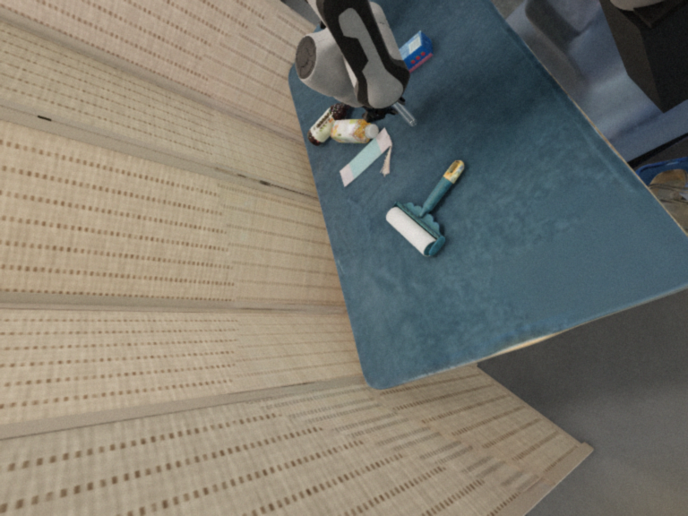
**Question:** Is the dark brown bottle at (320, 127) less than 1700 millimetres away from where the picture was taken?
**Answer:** Yes

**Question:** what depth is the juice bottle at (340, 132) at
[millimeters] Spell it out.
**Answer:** One thousand forty-eight millimetres

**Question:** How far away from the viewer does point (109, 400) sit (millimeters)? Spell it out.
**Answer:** Six hundred eighty-two millimetres

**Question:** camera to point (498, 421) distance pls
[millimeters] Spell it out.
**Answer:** One thousand fifty millimetres

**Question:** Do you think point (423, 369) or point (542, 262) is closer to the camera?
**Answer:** Point (542, 262)

